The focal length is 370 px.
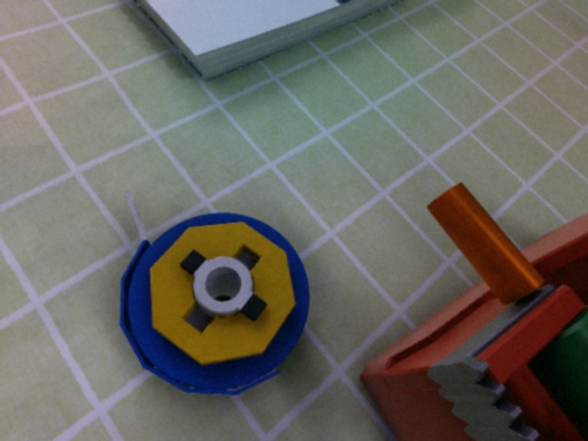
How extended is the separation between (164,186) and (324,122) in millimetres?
95

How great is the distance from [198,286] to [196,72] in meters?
0.141

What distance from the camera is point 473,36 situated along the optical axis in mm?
271

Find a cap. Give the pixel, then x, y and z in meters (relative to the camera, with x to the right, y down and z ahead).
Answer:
(277, 286), at (-0.006, 0.023, 0.126)

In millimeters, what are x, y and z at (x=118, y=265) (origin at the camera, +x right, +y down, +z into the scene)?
(-74, 19, 155)

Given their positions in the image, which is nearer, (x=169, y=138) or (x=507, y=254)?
(x=507, y=254)

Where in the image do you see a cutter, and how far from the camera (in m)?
(459,364), 0.082 m

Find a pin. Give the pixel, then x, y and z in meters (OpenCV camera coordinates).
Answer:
(472,242), at (0.049, 0.006, 0.101)

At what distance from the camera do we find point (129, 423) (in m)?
0.132

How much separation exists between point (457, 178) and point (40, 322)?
0.211 m

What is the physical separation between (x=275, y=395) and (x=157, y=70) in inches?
6.97

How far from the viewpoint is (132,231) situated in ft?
0.534

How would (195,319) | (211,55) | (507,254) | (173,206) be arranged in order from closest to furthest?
(507,254), (195,319), (173,206), (211,55)

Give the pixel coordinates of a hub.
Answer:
(226, 276)

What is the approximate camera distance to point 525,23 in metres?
0.291

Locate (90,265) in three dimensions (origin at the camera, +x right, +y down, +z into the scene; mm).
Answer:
(-85, 19, 153)

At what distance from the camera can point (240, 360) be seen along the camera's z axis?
4.72 inches

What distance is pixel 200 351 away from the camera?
0.113 m

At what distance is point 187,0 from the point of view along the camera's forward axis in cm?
20.3

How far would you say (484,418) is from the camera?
0.083 m

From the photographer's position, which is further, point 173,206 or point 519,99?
point 519,99
